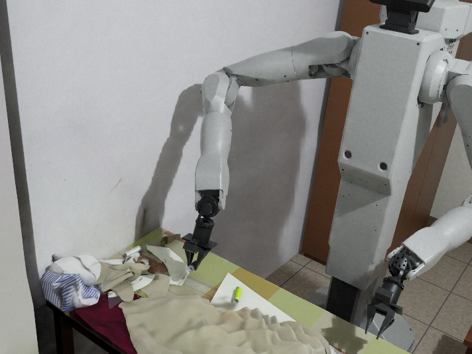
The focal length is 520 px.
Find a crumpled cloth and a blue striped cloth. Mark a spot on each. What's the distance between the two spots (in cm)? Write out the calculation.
Crumpled cloth: pixel (69, 266), depth ≈ 154.9 cm
Blue striped cloth: pixel (67, 299), depth ≈ 151.4 cm
Difference across the image ≈ 9.4 cm
Depth difference = 154.9 − 151.4 = 3.5 cm
Straight-line distance = √(difference across the image² + depth difference²) = √(9.4² + 3.5²) = 10.0 cm
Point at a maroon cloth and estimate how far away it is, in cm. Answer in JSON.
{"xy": [116, 328], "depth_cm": 149.0}
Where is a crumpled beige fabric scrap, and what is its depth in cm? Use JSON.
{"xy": [122, 279], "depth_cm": 165.0}
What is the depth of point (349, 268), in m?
1.851
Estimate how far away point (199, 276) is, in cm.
177.9
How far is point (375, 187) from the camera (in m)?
1.677
